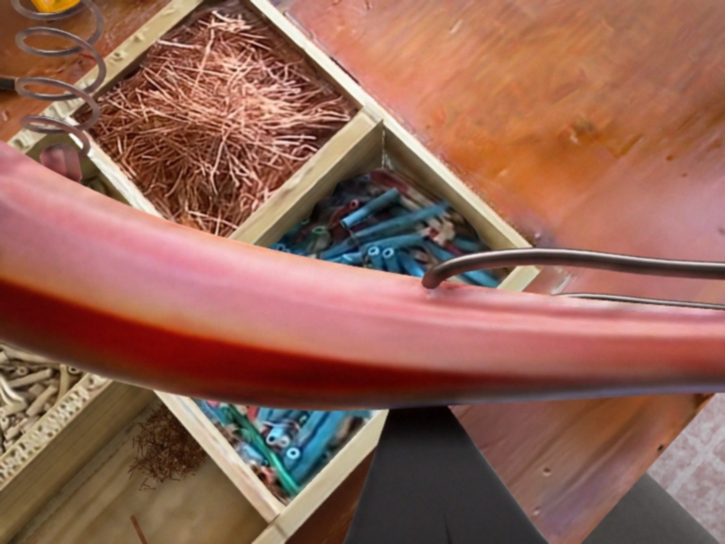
Q: Which one is more in the foreground, the pruning shears at (143,282) or the blue tube at (391,193)? Answer in a sentence.
A: Of the pruning shears at (143,282) and the blue tube at (391,193), the one in front from the camera's view is the pruning shears.
Q: The spot at pixel (233,136) vs the spot at pixel (552,267), which is nearer the lens? Answer in a sentence.
A: Of the spot at pixel (233,136) and the spot at pixel (552,267), the shallower in depth is the spot at pixel (233,136).
Q: What's the as-the-crow-flies distance from the blue tube at (391,193) to the pruning shears at (143,282)? Roughly is fine. Answer in a sentence.
A: distance from the blue tube at (391,193) to the pruning shears at (143,282) is roughly 16 cm
Q: If you stretched a string from the spot at pixel (552,267) straight to the spot at pixel (488,342), how long would it be? Roughly is fine. Answer in a sentence.
A: The direct distance between the spot at pixel (552,267) and the spot at pixel (488,342) works out to 20 cm.
Q: By how much does the camera's distance to the spot at pixel (527,12) exceed its distance to the spot at pixel (210,460)? Roughly is fine. Answer in a sentence.
A: The depth gap between the spot at pixel (210,460) and the farther spot at pixel (527,12) is 5 cm.
Q: What's the depth of the spot at pixel (162,130) in this frame? Roughly is fine. Answer in a sentence.
A: The camera sees the spot at pixel (162,130) at a depth of 22 cm.
Q: Guess how far the spot at pixel (251,217) is from the lens. Roughly is fine. Answer in a sentence.
A: The distance from the camera to the spot at pixel (251,217) is 21 cm.
Q: Give me the depth of the spot at pixel (488,342). Roughly is fine. Answer in a sentence.
A: The spot at pixel (488,342) sits 7 cm from the camera.
